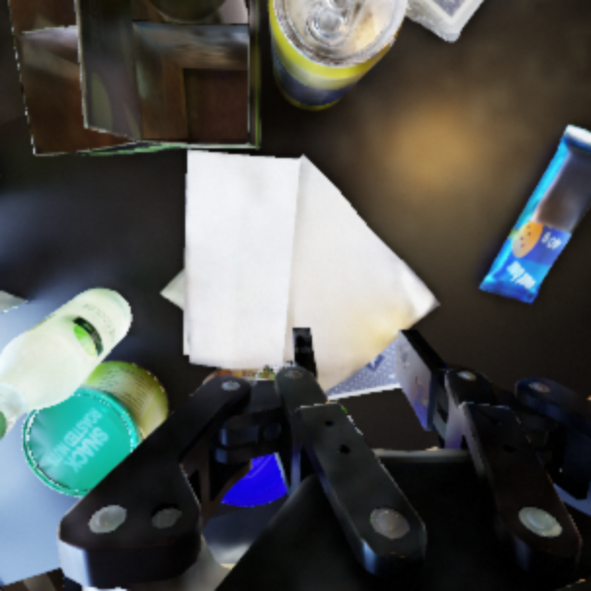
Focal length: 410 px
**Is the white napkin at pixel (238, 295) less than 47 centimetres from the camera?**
yep

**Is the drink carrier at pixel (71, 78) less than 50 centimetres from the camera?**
yep

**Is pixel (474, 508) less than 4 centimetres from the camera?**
nope

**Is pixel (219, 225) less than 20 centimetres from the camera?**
nope

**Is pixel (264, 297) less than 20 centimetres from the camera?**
nope

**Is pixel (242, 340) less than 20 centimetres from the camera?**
nope

